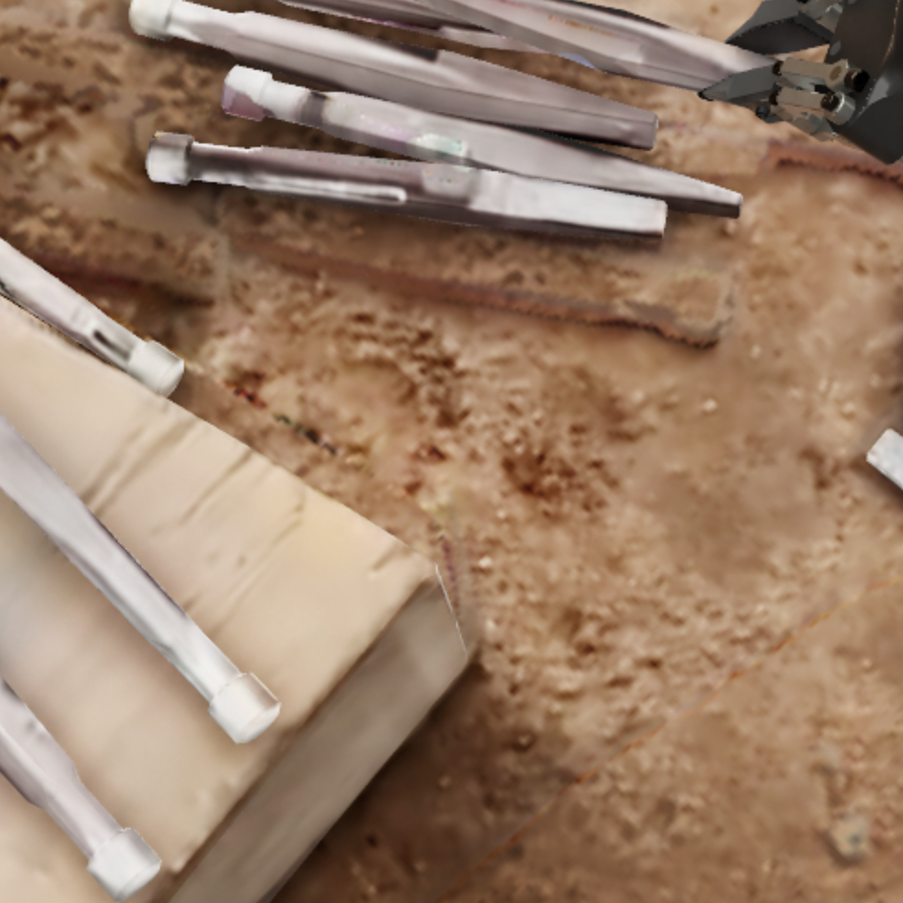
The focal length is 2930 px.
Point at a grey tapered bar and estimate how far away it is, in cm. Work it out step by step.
Location: (547, 24)
Edge pixels: (577, 62), (595, 5)
Apparent size = sqrt((595 - 577)**2 + (62 - 5)**2) = 60 px
Physical size ~ 2.3 cm
Distance = focal length * physical size / apparent size = 2930 * 2.3 / 60 = 112.3 cm
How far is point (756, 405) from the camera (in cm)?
111.9
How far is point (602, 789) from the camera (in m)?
1.082
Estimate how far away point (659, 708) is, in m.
1.088
